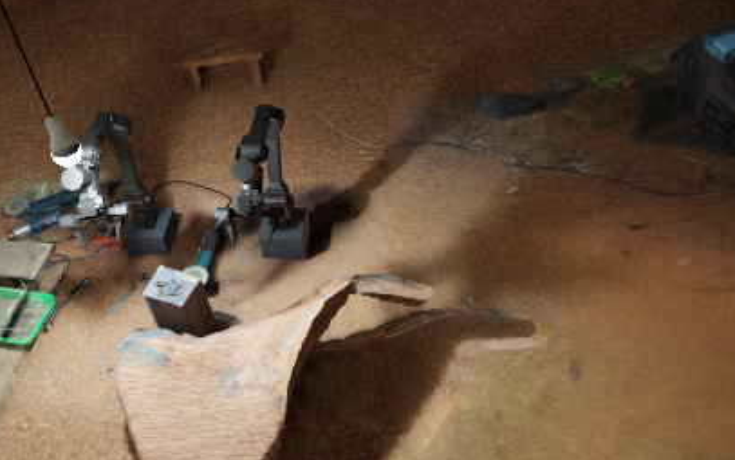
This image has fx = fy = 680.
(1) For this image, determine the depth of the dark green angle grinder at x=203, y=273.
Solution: 2.08 metres.
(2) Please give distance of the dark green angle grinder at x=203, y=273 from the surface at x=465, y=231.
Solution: 0.85 metres.
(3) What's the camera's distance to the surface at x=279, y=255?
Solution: 2.19 metres.
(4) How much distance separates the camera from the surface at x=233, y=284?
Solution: 2.15 metres.
